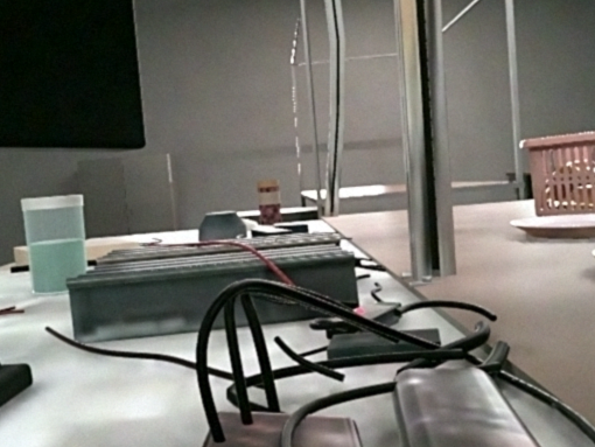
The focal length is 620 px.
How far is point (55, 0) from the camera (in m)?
0.150
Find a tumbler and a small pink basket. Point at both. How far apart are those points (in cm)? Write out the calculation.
Tumbler: at (63, 215), depth ≈ 81.3 cm
Small pink basket: at (580, 148), depth ≈ 110.4 cm
Difference in the image plane ≈ 83.9 cm
Depth difference = 110.4 - 81.3 = 29.1 cm
Straight-line distance = √(difference in the image plane² + depth difference²) = √(83.9² + 29.1²) = 88.8 cm
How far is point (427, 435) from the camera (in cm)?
22.7
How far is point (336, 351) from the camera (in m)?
0.403
